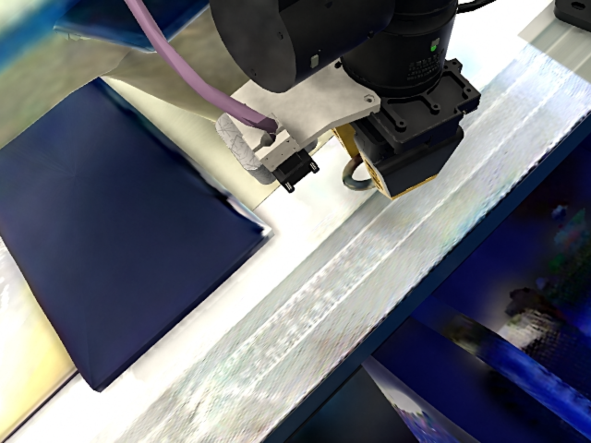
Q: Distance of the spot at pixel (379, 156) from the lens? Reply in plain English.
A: About 0.429 meters from the camera.
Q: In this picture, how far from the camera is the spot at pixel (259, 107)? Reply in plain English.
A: Looks like 0.420 meters.
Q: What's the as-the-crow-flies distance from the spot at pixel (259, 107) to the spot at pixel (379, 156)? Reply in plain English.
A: Just about 0.070 meters.
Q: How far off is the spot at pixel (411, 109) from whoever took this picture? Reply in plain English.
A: 0.419 meters from the camera.
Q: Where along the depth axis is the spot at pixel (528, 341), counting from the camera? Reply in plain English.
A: Depth: 0.928 meters.
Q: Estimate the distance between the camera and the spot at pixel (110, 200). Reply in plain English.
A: It's 0.579 meters away.
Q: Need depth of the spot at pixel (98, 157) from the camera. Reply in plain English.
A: 0.597 meters, roughly.
